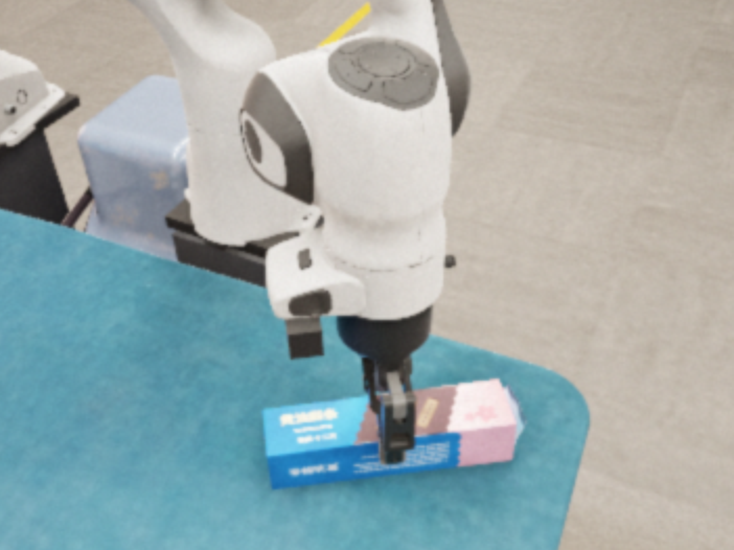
farther one between pixel (176, 143) and pixel (109, 488): pixel (176, 143)
farther one between pixel (65, 505) and pixel (159, 164): pixel (159, 164)
farther one between pixel (339, 385) and pixel (308, 448): pixel (339, 385)
pixel (88, 346) camera range: 33.8 in
distance pixel (176, 143) to pixel (308, 448): 23.0 in
